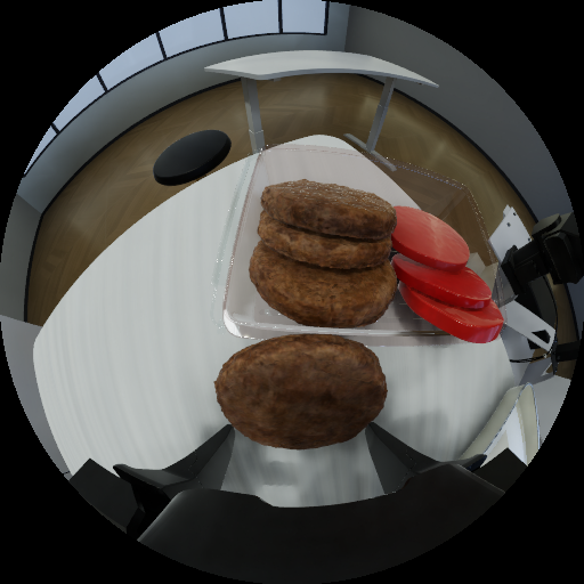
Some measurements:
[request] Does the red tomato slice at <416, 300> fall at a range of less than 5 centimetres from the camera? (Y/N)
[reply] N
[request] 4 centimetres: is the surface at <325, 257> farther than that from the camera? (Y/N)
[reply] Y
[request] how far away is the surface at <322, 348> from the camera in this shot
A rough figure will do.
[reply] 8 centimetres
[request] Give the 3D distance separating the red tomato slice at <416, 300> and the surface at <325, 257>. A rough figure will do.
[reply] 6 centimetres
